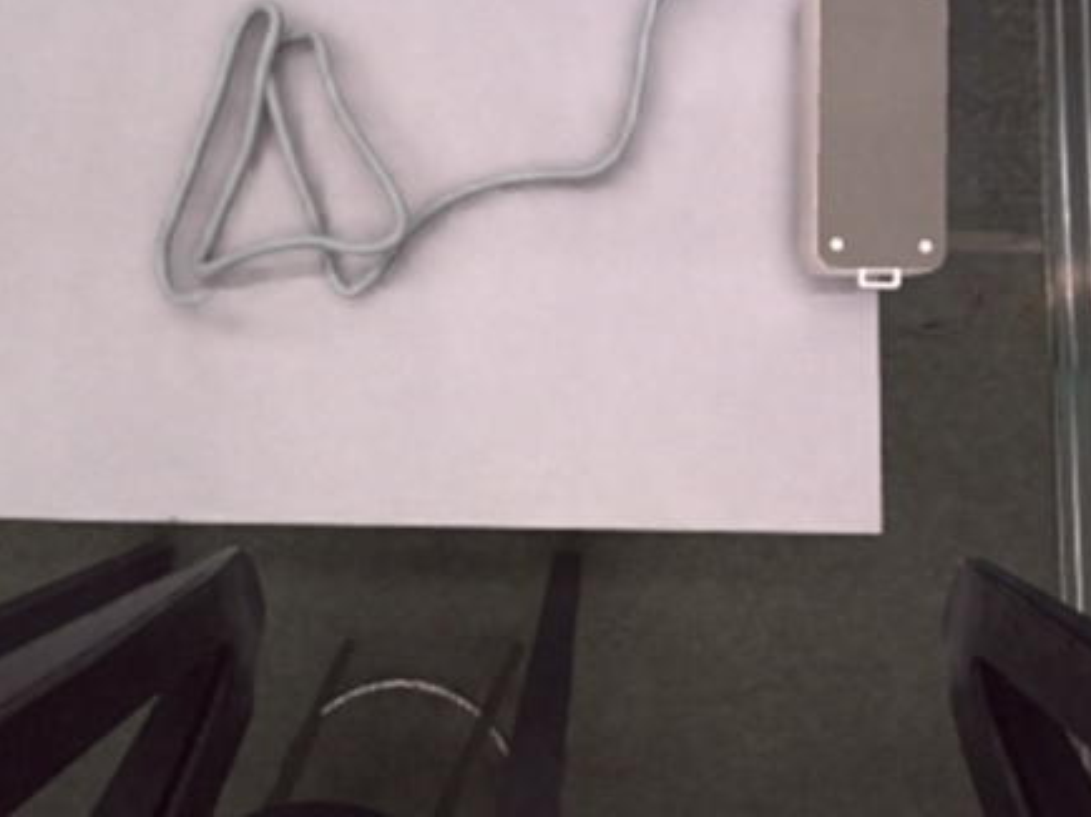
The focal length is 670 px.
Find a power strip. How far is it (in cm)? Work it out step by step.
Pixel: (888, 230)
Endpoints: (800, 115), (945, 115)
Span in pixels = 945 - 800 = 145 px
Physical span: about 7.4 cm
Depth = focal length * physical span / span in pixels = 670 * 7.4 / 145 = 34.2 cm
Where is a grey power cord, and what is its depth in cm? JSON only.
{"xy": [197, 149], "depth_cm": 36.9}
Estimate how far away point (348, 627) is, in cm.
101.2
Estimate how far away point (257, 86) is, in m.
0.373
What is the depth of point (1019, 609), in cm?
7.7
